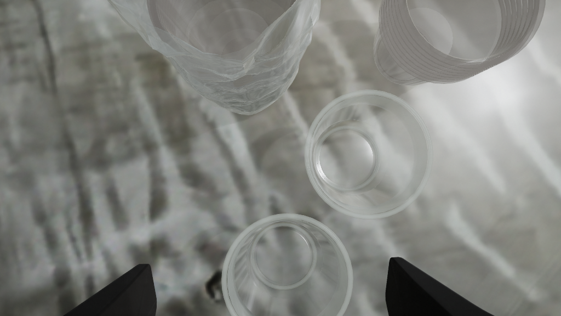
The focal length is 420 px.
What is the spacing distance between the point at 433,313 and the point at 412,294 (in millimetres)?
11

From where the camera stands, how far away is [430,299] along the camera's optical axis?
8.2 cm

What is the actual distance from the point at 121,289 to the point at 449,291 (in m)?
0.068

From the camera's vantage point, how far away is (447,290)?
8.5 cm

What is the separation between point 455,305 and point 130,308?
67 millimetres

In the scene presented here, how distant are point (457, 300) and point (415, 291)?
1.1 cm

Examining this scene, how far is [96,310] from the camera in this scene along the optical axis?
0.079 metres

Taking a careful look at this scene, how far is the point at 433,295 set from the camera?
8.2 centimetres

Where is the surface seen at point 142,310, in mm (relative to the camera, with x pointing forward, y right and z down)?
(100, -33, 36)

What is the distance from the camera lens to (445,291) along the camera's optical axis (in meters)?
0.084

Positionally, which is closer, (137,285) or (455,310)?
(455,310)

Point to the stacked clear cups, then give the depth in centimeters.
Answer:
[280, 48], 9.9 centimeters

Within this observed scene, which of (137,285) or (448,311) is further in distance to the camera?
(137,285)

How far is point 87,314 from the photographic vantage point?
77 millimetres

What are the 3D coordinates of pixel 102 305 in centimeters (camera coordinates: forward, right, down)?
(8.1, -3.4, 2.8)

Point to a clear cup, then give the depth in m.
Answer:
(285, 260), 0.194 m

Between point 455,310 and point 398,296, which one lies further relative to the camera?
point 398,296

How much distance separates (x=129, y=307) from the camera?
91 millimetres

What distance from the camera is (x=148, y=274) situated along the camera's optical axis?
0.106 meters
